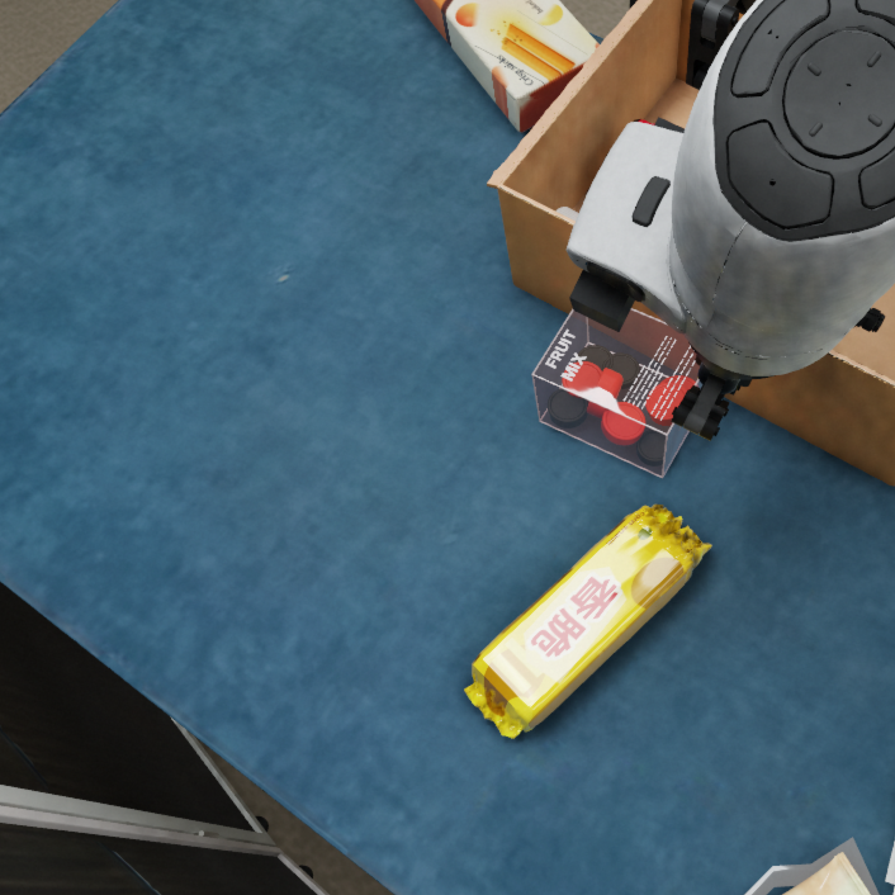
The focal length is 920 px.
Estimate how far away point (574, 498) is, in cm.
70.9
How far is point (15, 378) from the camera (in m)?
0.791
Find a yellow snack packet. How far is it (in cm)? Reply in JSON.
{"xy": [534, 656], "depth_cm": 63.0}
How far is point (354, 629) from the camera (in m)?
0.691
